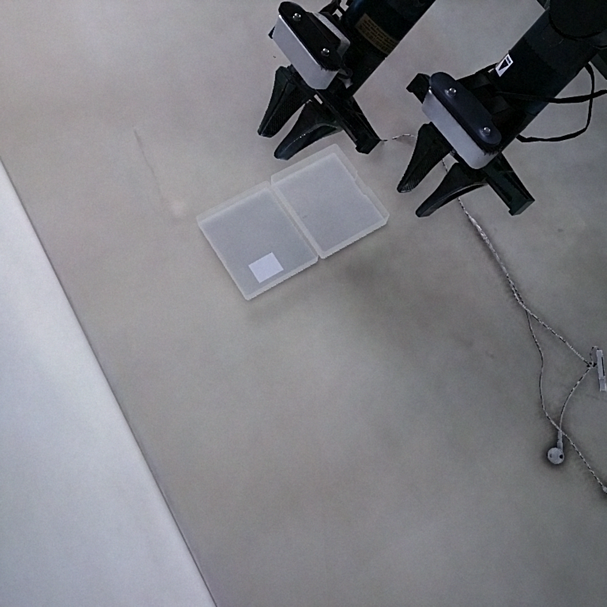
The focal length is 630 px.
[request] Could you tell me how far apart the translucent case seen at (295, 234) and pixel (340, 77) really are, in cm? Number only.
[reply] 19.1
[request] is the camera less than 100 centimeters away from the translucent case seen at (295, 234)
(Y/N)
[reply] Y.
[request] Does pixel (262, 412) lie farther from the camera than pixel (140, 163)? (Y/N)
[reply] N.
